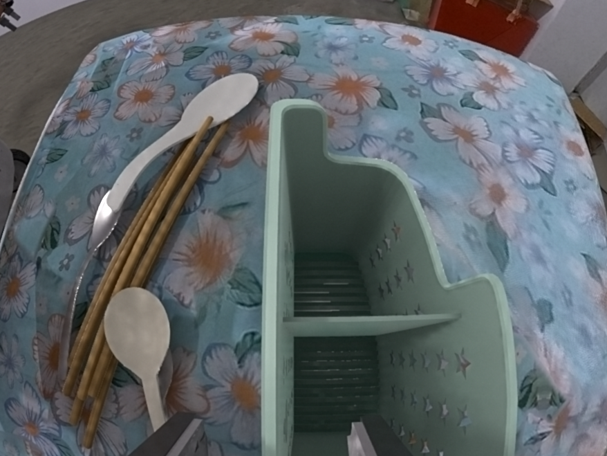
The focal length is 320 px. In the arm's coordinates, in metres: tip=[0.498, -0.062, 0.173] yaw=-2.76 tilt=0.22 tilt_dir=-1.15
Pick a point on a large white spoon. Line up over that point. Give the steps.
Large white spoon: pixel (223, 103)
Spot straight below the gripper: (290, 394)
Gap right in the picture ~ -0.064 m
Gap up in the picture ~ 0.227 m
Picture right, in the arm's axes = (cos(yaw), sin(yaw)) = (cos(-2.76), sin(-2.76)) = (-0.928, -0.372)
Picture up, in the arm's axes = (-sin(yaw), cos(yaw)) = (0.372, -0.928)
Move = gap right * picture right + gap up * picture up = -0.064 * (-0.928, -0.372) + 0.227 * (0.372, -0.928) = (0.144, -0.187) m
New position = tip + move = (0.498, -0.062) + (0.144, -0.187) = (0.642, -0.249) m
Distance to move = sqrt(0.144**2 + (-0.187)**2) = 0.236 m
Lined up already (within 0.02 m)? 0.236 >= 0.02, so no
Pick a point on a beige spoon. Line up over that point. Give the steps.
Beige spoon: pixel (133, 310)
Spot straight below the gripper: (290, 394)
Gap right in the picture ~ -0.110 m
Gap up in the picture ~ 0.044 m
Picture right, in the arm's axes = (cos(yaw), sin(yaw)) = (cos(-2.76), sin(-2.76)) = (-0.928, -0.372)
Picture up, in the arm's axes = (-sin(yaw), cos(yaw)) = (0.372, -0.928)
Move = gap right * picture right + gap up * picture up = -0.110 * (-0.928, -0.372) + 0.044 * (0.372, -0.928) = (0.118, 0.000) m
New position = tip + move = (0.498, -0.062) + (0.118, 0.000) = (0.616, -0.062) m
Distance to move = sqrt(0.118**2 + 0.000**2) = 0.118 m
Lined up already (within 0.02 m)? 0.118 >= 0.02, so no
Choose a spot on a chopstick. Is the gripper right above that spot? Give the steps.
Chopstick: pixel (192, 147)
Spot straight below the gripper: (290, 394)
Gap right in the picture ~ -0.079 m
Gap up in the picture ~ 0.170 m
Picture right, in the arm's axes = (cos(yaw), sin(yaw)) = (cos(-2.76), sin(-2.76)) = (-0.928, -0.372)
Picture up, in the arm's axes = (-sin(yaw), cos(yaw)) = (0.372, -0.928)
Move = gap right * picture right + gap up * picture up = -0.079 * (-0.928, -0.372) + 0.170 * (0.372, -0.928) = (0.137, -0.128) m
New position = tip + move = (0.498, -0.062) + (0.137, -0.128) = (0.635, -0.190) m
Distance to move = sqrt(0.137**2 + (-0.128)**2) = 0.187 m
Lined up (within 0.02 m)? 0.187 >= 0.02, so no
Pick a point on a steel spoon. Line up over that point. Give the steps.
Steel spoon: pixel (108, 219)
Spot straight below the gripper: (290, 394)
Gap right in the picture ~ -0.157 m
Gap up in the picture ~ 0.121 m
Picture right, in the arm's axes = (cos(yaw), sin(yaw)) = (cos(-2.76), sin(-2.76)) = (-0.928, -0.372)
Picture up, in the arm's axes = (-sin(yaw), cos(yaw)) = (0.372, -0.928)
Move = gap right * picture right + gap up * picture up = -0.157 * (-0.928, -0.372) + 0.121 * (0.372, -0.928) = (0.191, -0.054) m
New position = tip + move = (0.498, -0.062) + (0.191, -0.054) = (0.689, -0.116) m
Distance to move = sqrt(0.191**2 + (-0.054)**2) = 0.198 m
Lined up already (within 0.02 m)? 0.198 >= 0.02, so no
